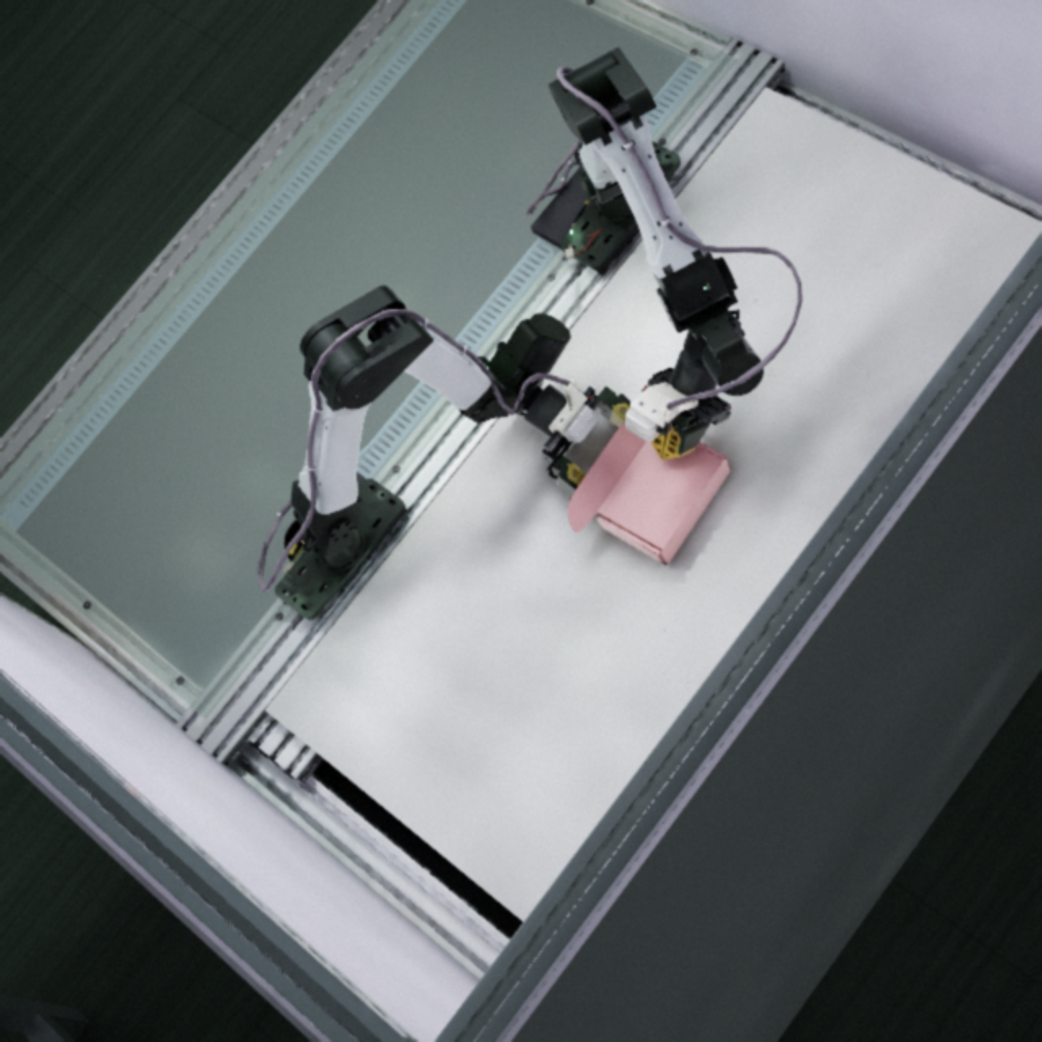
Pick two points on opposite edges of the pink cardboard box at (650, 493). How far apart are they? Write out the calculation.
Actual size ~ 14.8 cm
Edges: (597, 458), (695, 523)
Size in pixels = sqrt((695 - 597)**2 + (523 - 458)**2) = 118 px
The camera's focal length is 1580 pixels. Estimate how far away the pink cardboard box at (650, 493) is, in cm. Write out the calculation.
Depth = focal length * actual size / size in pixels = 1580 * 14.8 / 118 = 198.2 cm
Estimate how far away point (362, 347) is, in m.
1.779
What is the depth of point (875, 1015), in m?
2.473
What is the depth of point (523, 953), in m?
0.937
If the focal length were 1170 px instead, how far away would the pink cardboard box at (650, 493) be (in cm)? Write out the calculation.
Depth = focal length * actual size / size in pixels = 1170 * 14.8 / 118 = 146.7 cm
